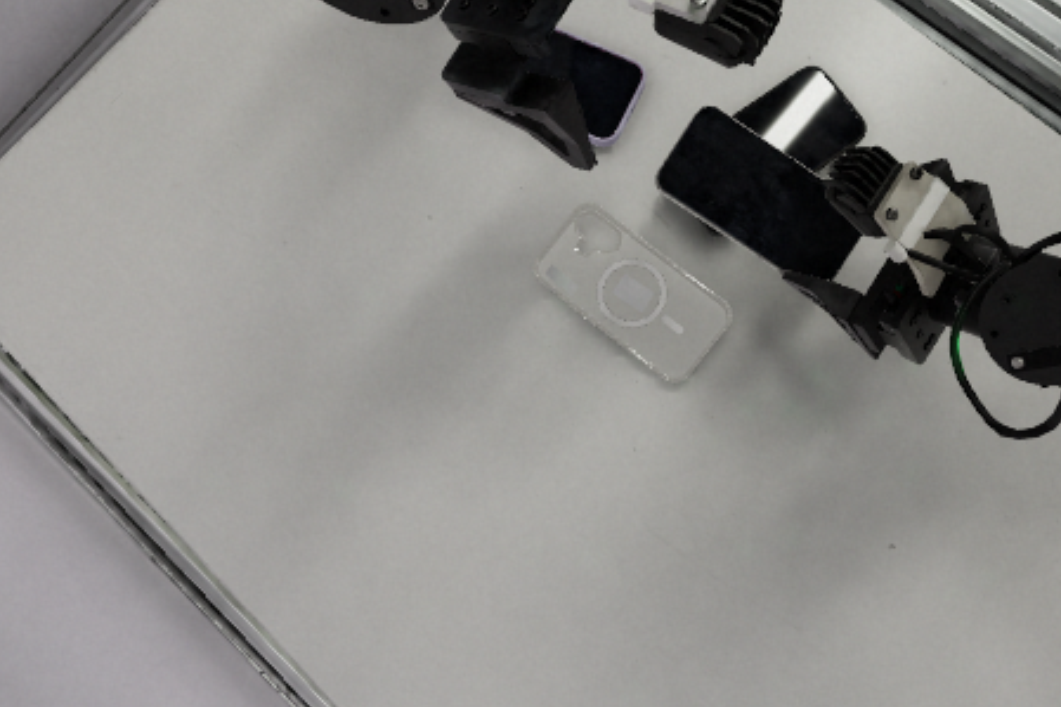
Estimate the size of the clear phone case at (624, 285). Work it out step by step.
Actual span ≈ 15.4 cm
Endpoints: (556, 231), (708, 351)
Span in the image = sqrt((708 - 556)^2 + (351 - 231)^2) = 194 px
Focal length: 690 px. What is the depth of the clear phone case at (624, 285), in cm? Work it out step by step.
Depth = focal length * actual span / span in the image = 690 * 15.4 / 194 = 54.8 cm
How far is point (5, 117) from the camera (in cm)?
62.8
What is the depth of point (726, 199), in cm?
48.9
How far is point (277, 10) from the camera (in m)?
0.610
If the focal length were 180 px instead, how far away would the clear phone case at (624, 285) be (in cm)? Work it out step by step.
Depth = focal length * actual span / span in the image = 180 * 15.4 / 194 = 14.3 cm
